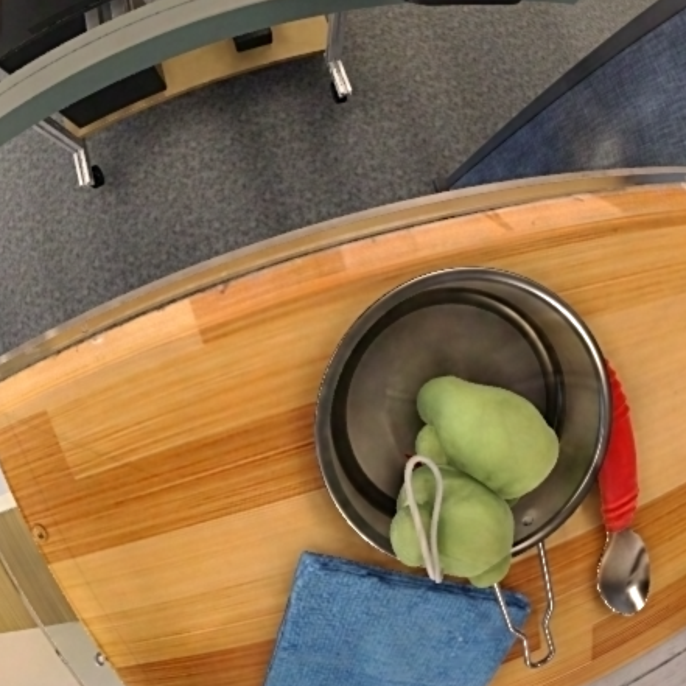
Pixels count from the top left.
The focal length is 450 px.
The spoon at (624, 562) is less than 27 centimeters from camera, true?
yes
Can you tell me which is farther away, the spot at pixel (514, 111) or the blue towel at (338, 629)? Tell me briefly.
The spot at pixel (514, 111) is farther.
Please tell me the depth of the spot at pixel (240, 451) as seen from the camera. Tell me briefly.
Roughly 15.3 centimeters.
Along the viewing direction, how far away is the spot at pixel (321, 291)? Tell me briefly.
That's 15.3 centimeters.
I need to know which of the spot at pixel (520, 266) and the spot at pixel (97, 94) is farther from the camera. Tell me briefly.
The spot at pixel (97, 94) is the farther one.
What distance separates the spot at pixel (577, 8) from the camera? Tell me briefly.
Depth: 75.5 centimeters.
Please tell me the depth of the spot at pixel (595, 590) as seen from the camera. Tell me briefly.
It's 17.0 centimeters away.
